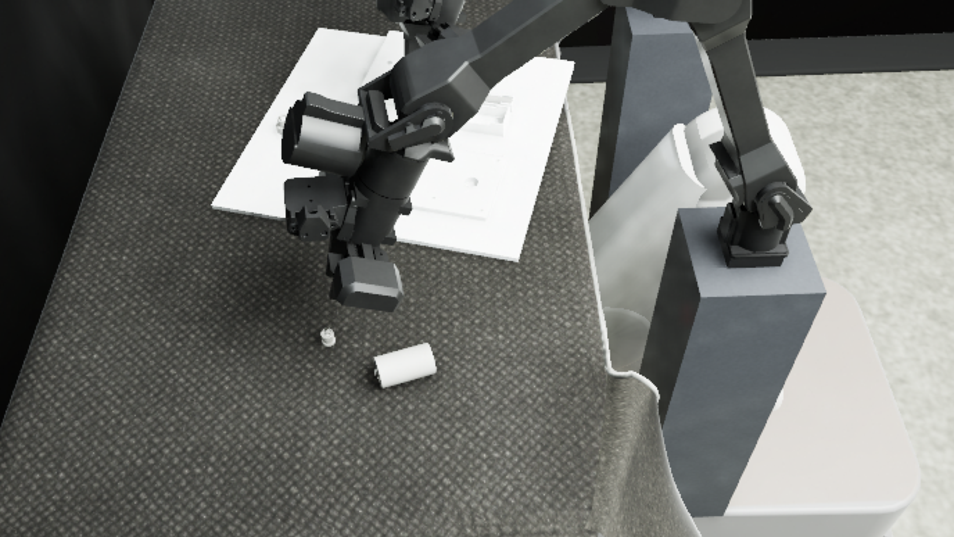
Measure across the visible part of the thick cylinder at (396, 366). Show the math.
Actual span ≈ 6.3 cm
Opposite edges: (374, 373), (433, 357)
Apparent span = √((433 - 374)² + (373 - 357)²) = 61 px
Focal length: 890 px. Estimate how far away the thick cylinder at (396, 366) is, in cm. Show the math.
Depth = focal length × actual span / apparent span = 890 × 6.3 / 61 = 91.9 cm
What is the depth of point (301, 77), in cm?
124.8
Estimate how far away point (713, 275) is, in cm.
101.0
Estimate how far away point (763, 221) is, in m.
0.94
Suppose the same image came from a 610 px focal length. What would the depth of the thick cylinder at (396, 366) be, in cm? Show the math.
Depth = focal length × actual span / apparent span = 610 × 6.3 / 61 = 63.0 cm
